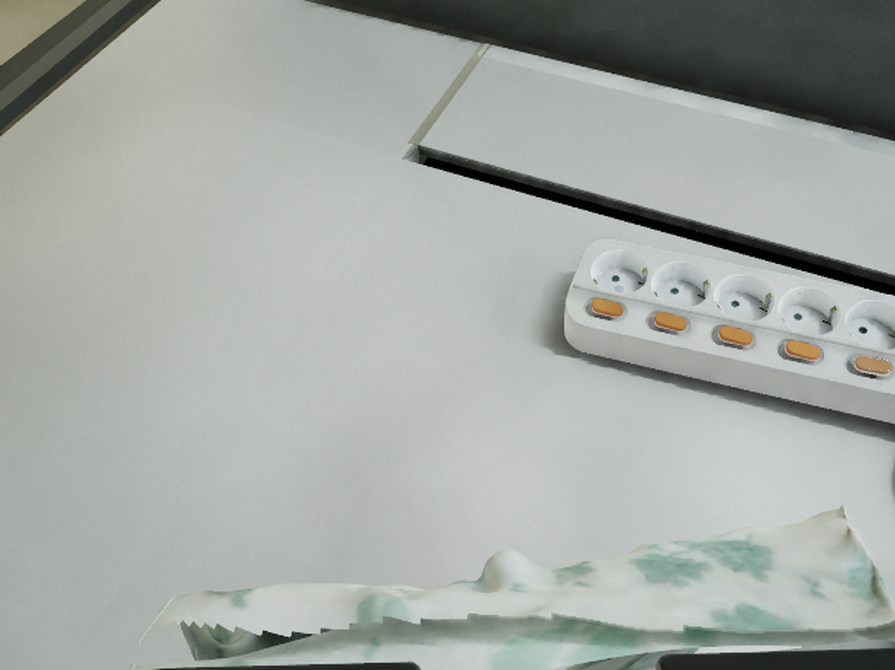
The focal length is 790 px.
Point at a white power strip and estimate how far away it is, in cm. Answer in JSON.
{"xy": [875, 344], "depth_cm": 51.3}
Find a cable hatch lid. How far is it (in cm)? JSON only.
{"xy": [525, 116], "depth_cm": 68.4}
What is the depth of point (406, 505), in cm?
48.1
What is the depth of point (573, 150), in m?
0.660
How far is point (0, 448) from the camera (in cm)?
50.4
